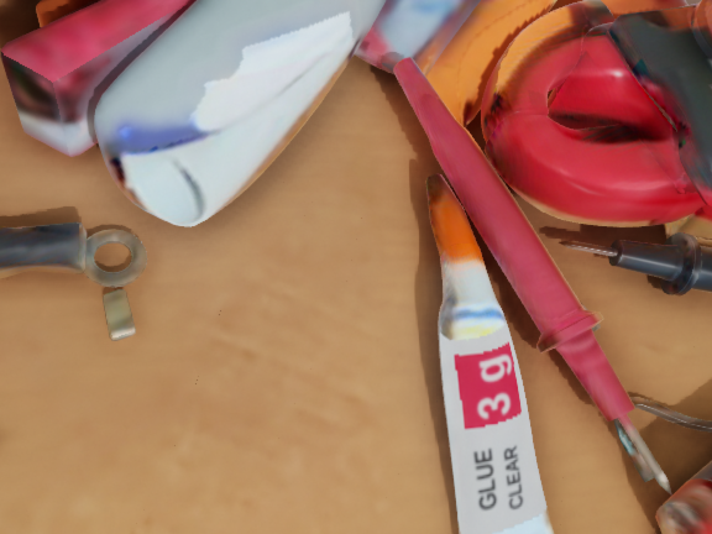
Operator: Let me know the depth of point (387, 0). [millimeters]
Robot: Estimated at 168 millimetres.
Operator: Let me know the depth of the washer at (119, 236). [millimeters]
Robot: Estimated at 130 millimetres.
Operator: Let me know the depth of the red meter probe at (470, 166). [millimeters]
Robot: Estimated at 145 millimetres.
